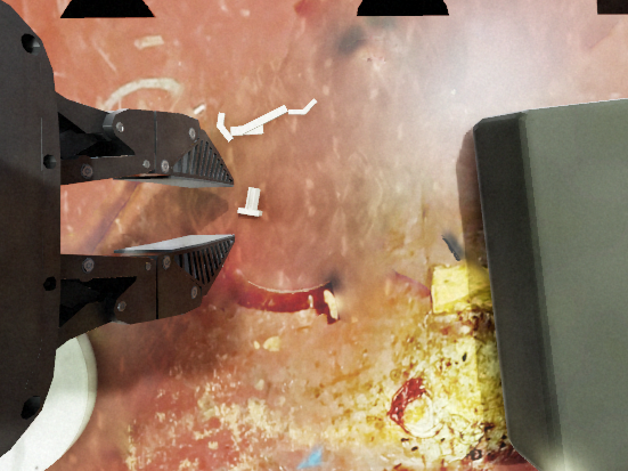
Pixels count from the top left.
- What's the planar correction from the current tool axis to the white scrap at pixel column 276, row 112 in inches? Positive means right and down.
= 1.2, -2.7
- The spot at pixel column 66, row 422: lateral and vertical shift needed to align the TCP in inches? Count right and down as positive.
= -4.3, 5.6
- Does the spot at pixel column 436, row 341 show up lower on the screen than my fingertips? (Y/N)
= Y
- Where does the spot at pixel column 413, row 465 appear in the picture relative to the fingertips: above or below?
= below
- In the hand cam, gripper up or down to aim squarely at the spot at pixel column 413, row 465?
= down
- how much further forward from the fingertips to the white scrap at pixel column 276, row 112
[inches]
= 1.4
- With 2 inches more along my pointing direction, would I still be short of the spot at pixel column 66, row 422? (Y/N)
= N
